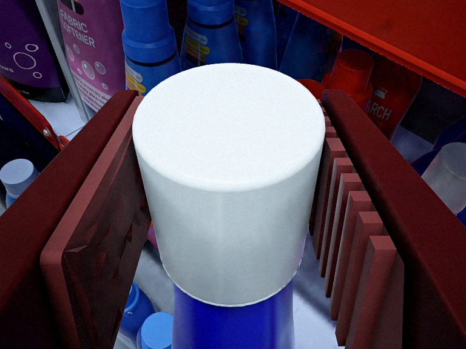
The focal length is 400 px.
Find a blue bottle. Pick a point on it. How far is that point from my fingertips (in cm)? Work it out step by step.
Where the fingertips would meet: at (230, 145), depth ≈ 7.8 cm
Blue bottle: at (224, 255), depth ≈ 5.9 cm
Forward = object depth - fingertip depth = 5.9 - 7.8 = -1.9 cm
Right of the fingertips ≈ -0.1 cm
Down from the fingertips ≈ 1.8 cm
Straight-line distance = √(forward² + right² + down²) = √((-1.9)² + (-0.1)² + 1.8²) = 2.6 cm
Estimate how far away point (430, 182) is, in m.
0.224
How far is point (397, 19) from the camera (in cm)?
8.9
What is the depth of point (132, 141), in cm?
6.0
